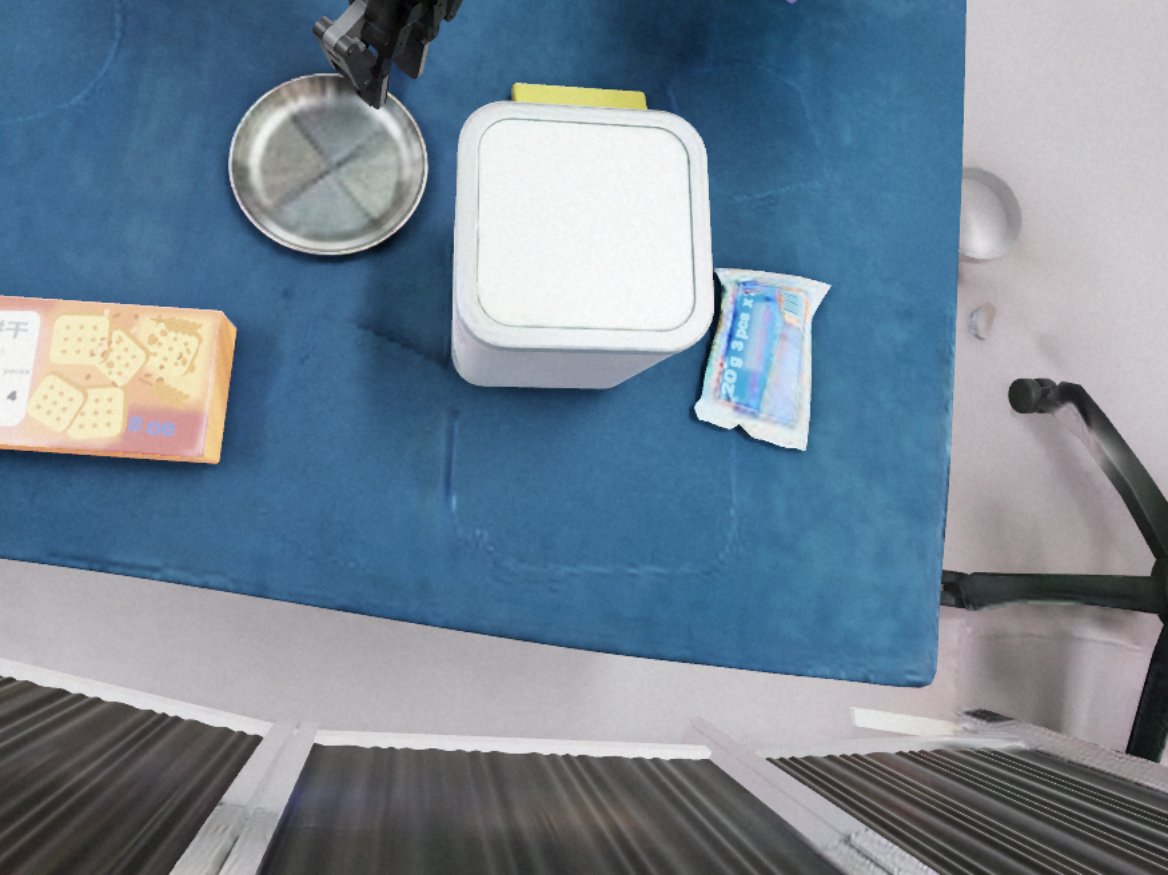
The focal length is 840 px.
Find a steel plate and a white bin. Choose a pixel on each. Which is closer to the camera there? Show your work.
Steel plate: at (291, 152), depth: about 61.5 cm
White bin: at (590, 271), depth: about 44.8 cm
Comparison: 44.8 < 61.5
Closer to the camera: white bin
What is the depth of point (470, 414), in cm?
59.2
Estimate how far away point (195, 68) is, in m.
0.622
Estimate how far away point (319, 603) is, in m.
0.553
